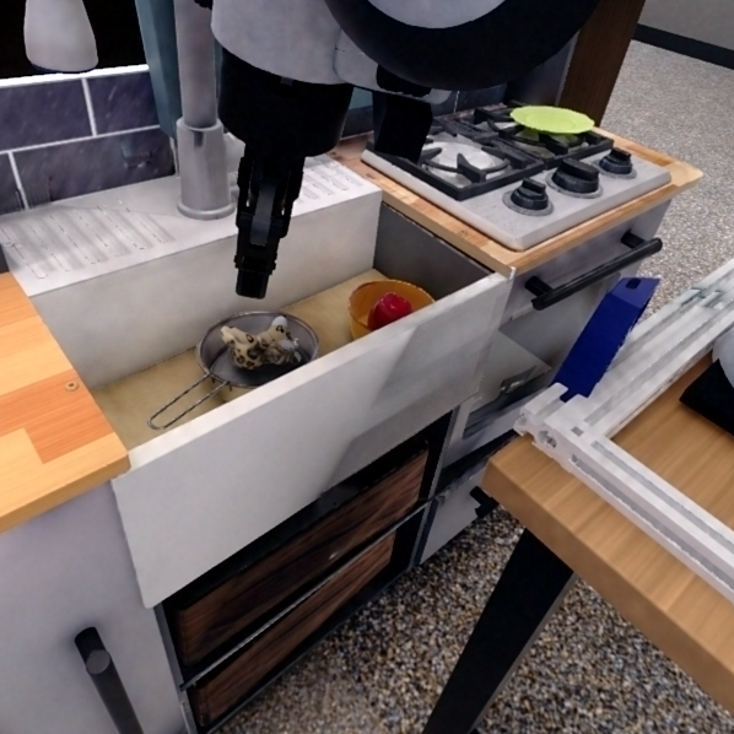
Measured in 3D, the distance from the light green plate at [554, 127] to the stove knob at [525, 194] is 16.4 centimetres.
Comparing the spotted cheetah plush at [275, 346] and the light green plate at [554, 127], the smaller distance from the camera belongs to the spotted cheetah plush.
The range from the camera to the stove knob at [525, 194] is 51.8 centimetres.
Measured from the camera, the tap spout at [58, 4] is 29.1 centimetres away.
